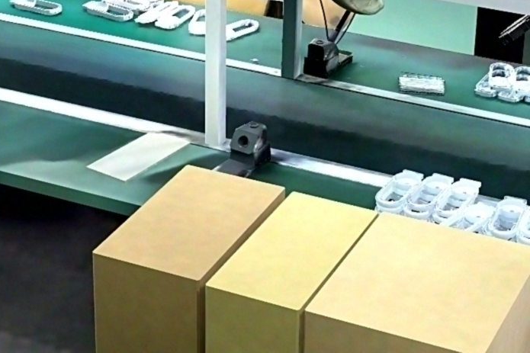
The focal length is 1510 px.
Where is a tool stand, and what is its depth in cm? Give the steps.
Pixel: (334, 58)
Endpoints: (323, 78), (332, 42)
Apparent size = √((332 − 323)² + (78 − 42)²) = 37 px
Actual size ≈ 10.2 cm
Depth = focal length × actual size ÷ apparent size = 1510 × 10.2 ÷ 37 = 416.3 cm
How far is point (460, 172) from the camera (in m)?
3.61
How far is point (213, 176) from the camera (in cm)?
315.6
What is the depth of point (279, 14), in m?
4.63
